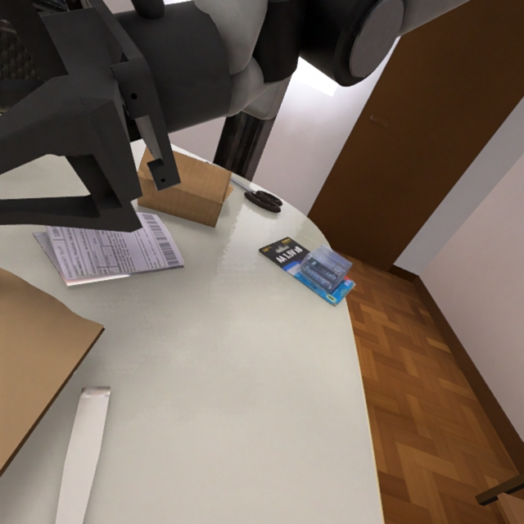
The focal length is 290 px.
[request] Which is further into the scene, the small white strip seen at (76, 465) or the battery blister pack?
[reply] battery blister pack
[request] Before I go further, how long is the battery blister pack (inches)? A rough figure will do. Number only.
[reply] 5
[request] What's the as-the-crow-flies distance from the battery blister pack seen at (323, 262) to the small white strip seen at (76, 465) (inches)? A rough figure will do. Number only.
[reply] 12
